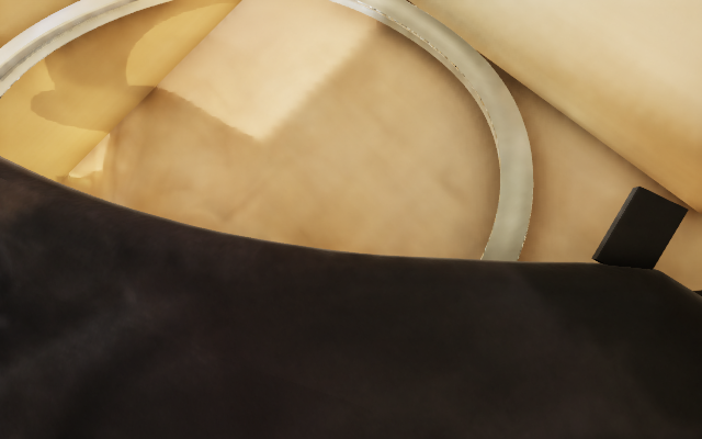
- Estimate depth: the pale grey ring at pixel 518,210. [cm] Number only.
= 18.4
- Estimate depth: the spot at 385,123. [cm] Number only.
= 24.3
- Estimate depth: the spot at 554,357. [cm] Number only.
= 11.9
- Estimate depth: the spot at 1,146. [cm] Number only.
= 26.2
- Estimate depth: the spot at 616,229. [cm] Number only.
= 13.0
